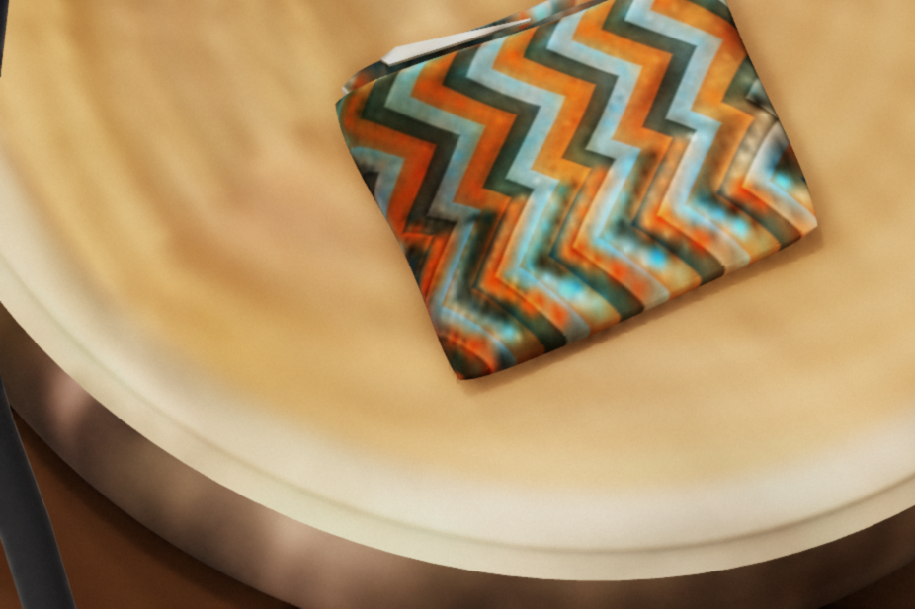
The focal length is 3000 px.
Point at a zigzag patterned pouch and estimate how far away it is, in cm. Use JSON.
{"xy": [673, 190], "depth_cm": 73.5}
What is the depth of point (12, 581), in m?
0.753
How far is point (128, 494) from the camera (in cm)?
74.3
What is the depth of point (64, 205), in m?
0.728
